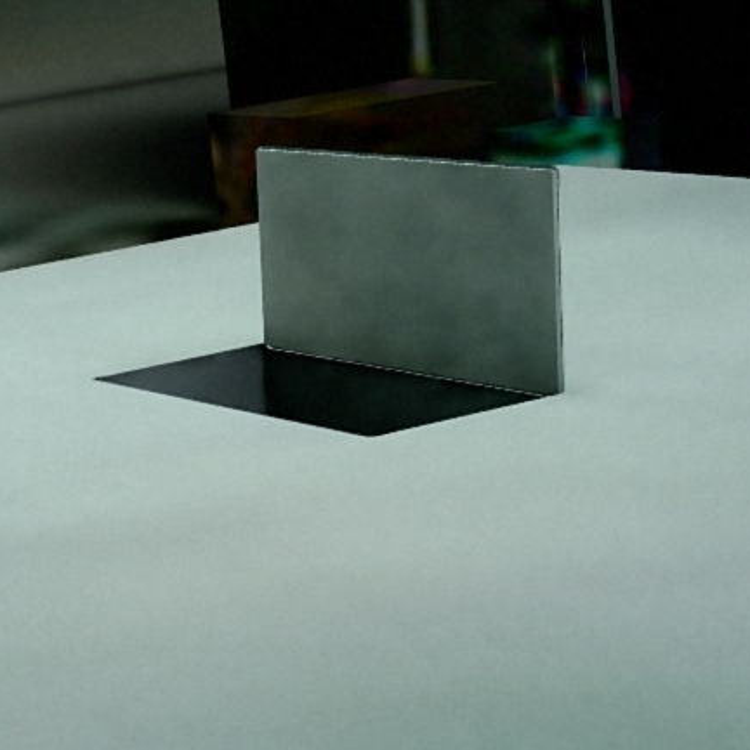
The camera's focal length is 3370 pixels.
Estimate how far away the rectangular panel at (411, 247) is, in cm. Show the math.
Actual size ≈ 11.4 cm
Opposite edges: (403, 371), (418, 156)
Size in the image = √((418 - 403)² + (371 - 156)²) = 216 px
Depth = focal length · actual size / size in the image = 3370 · 11.4 / 216 = 177.9 cm
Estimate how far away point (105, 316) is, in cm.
204.8
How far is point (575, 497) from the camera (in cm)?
140.4
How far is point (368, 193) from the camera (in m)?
1.765
